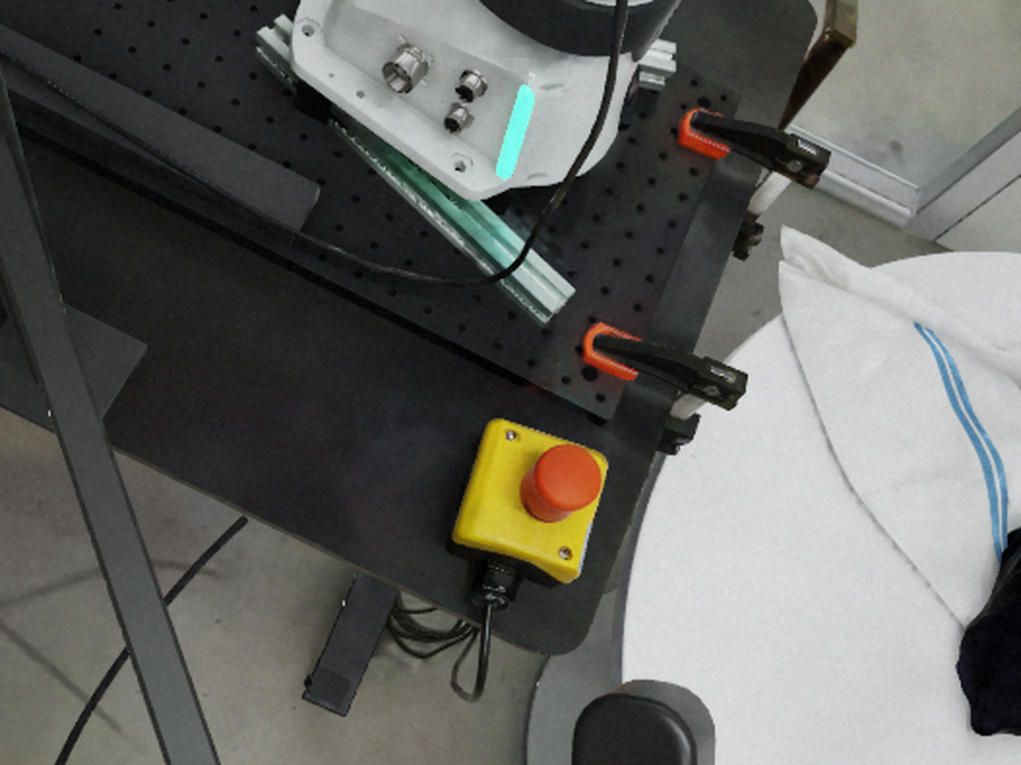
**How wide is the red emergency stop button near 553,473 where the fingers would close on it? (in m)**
Approx. 0.049 m

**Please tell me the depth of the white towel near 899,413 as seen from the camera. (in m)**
Approx. 0.856 m

